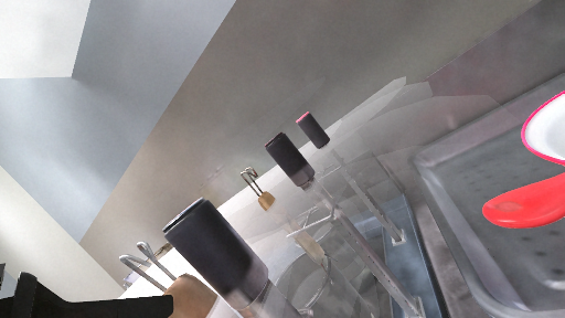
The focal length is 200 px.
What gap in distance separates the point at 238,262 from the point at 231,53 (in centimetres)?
64.3

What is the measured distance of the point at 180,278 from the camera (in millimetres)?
177

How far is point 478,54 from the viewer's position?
1.337 ft

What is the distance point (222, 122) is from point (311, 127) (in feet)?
1.434

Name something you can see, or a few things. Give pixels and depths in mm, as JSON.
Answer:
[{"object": "black cylinder", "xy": [294, 159], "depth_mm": 262}, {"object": "utensil", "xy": [188, 299], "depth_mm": 170}]

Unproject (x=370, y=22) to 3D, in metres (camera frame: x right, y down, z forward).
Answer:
(0.208, -0.323, 0.484)

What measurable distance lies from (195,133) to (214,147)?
9.3 centimetres

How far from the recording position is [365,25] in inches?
19.26

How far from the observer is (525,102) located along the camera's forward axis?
1.273 ft

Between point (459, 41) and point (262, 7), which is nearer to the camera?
point (459, 41)

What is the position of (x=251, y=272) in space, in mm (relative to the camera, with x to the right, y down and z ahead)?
(-20, 74, 133)

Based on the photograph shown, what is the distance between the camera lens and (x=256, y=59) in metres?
0.606

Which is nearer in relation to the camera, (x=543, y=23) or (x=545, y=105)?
(x=545, y=105)

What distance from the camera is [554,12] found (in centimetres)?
35.5

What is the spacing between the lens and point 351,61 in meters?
0.527

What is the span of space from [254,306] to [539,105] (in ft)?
1.923

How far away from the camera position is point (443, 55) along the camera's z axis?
1.518ft

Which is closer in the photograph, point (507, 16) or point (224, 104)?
point (507, 16)
